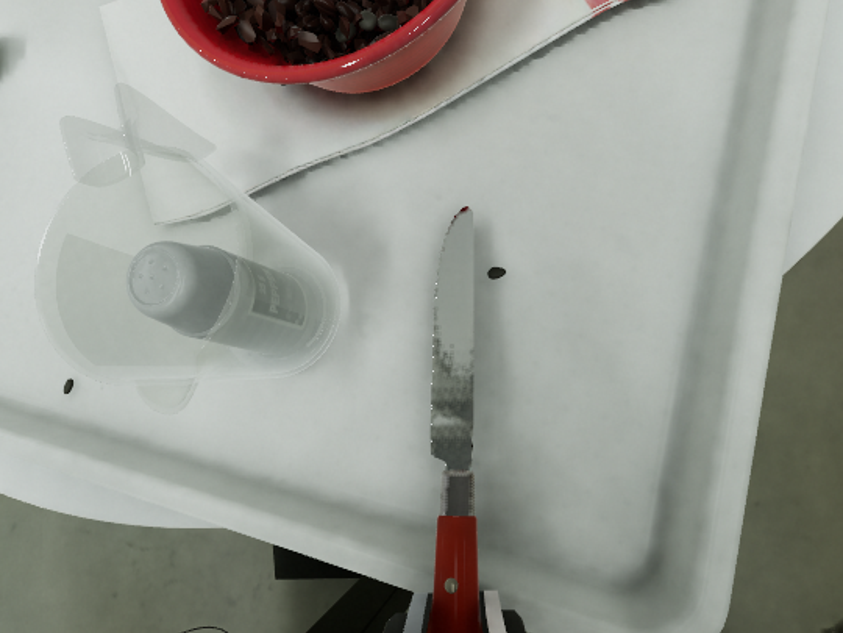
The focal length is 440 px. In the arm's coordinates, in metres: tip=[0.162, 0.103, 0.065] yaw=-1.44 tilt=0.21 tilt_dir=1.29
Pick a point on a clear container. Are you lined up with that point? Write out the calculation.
Clear container: pixel (147, 205)
Going straight down, the gripper lands at: (467, 588)
Gap right in the picture: about -0.120 m
Gap up in the picture: about 0.149 m
Picture right, in the arm's axes = (cos(yaw), sin(yaw)) = (cos(-1.44), sin(-1.44)) = (0.130, -0.991)
Picture up, in the arm's axes = (-sin(yaw), cos(yaw)) = (0.991, 0.130)
Move = gap right * picture right + gap up * picture up = -0.120 * (0.130, -0.991) + 0.149 * (0.991, 0.130) = (0.132, 0.138) m
Target = tip + move = (0.162, 0.103) + (0.132, 0.138) = (0.294, 0.241) m
Distance to move = sqrt(0.132^2 + 0.138^2) = 0.191 m
Lined up (within 0.02 m)? 0.191 >= 0.02, so no
